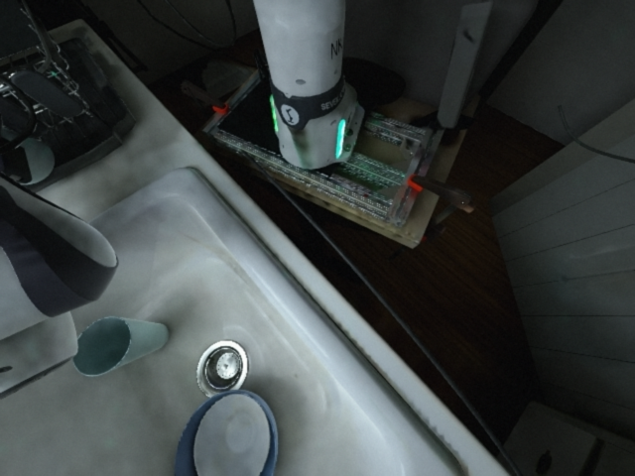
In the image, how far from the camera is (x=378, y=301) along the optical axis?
1.15 meters

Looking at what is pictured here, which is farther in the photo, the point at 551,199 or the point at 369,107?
the point at 551,199

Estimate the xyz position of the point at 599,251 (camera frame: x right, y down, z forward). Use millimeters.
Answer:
(1101, 52, 788)

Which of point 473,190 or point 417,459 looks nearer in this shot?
point 417,459

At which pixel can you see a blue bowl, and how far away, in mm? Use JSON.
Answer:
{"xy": [182, 462], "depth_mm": 343}

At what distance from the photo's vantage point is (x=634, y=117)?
2.342 ft

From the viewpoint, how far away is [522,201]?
3.633 ft

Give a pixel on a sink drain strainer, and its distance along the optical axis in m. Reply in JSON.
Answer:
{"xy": [224, 374], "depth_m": 0.460}

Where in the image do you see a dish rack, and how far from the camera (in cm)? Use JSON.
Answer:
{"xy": [45, 91], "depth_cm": 31.9}

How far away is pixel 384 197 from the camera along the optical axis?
1.314 ft

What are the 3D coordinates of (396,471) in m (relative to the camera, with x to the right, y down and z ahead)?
(0.090, 0.266, 0.230)

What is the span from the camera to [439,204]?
1.35m

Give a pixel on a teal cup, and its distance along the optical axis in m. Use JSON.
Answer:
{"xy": [110, 343], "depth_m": 0.389}

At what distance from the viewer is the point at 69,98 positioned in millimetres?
342

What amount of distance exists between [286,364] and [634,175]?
130.1 cm

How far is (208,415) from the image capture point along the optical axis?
0.38 m

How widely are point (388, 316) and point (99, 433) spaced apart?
1.09 metres

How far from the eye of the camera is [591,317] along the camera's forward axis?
0.81 meters

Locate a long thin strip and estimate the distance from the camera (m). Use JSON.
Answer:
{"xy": [377, 294], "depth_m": 0.221}

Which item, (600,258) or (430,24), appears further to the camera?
(600,258)

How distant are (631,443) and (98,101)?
5.593 ft

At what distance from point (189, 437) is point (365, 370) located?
361mm
